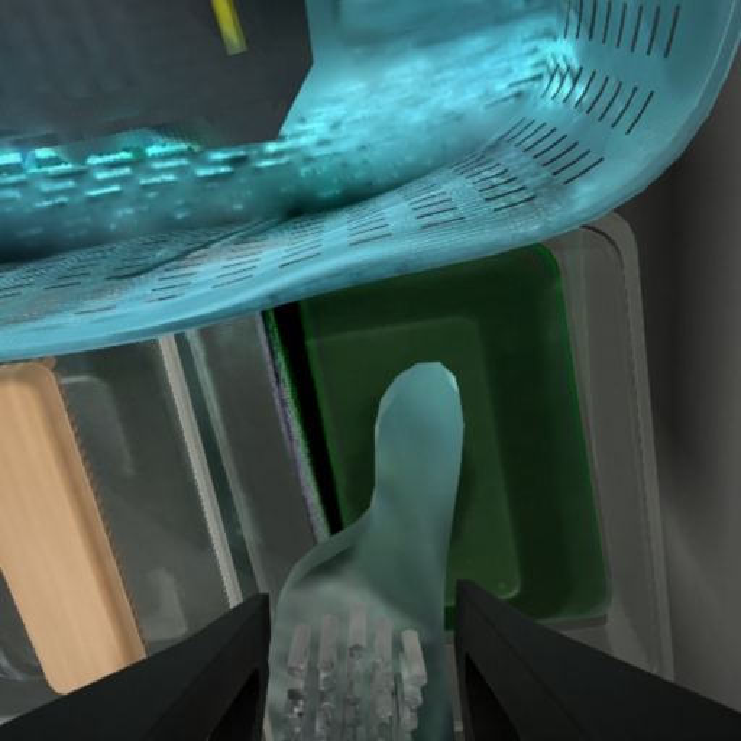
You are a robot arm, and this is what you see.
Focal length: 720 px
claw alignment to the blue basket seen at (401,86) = 1.1 cm to the right, 10.7 cm up.
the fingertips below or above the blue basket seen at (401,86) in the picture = Below.
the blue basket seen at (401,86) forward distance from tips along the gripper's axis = 10.0 cm.
